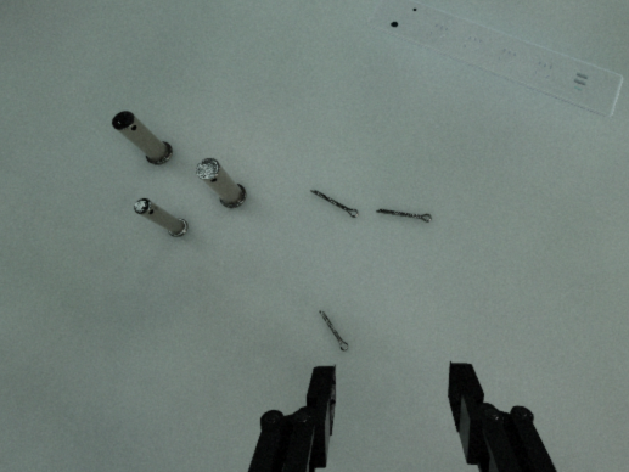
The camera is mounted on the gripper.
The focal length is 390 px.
Centering the tool tip on the thin silver metal pin near x=158, y=214 calls for a sideways translation of 0.185 m to the left.
The photo places the thin silver metal pin near x=158, y=214 at a depth of 0.320 m.
The end effector reaches the thick silver metal pin near x=125, y=124 with its fingertips after moving 0.222 m to the left, 0.090 m up and 0.201 m forward.
Of the clear flat strip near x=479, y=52 and point x=217, y=269, the fingers are closer to point x=217, y=269.
Projected onto the approach axis, the distance from the fingertips to point x=119, y=352 comes to 0.148 m.
From the hand camera's perspective, the thin silver metal pin near x=158, y=214 is offset from the gripper centerline by 0.018 m up.
From the hand's current position, point x=119, y=352 is to the left.
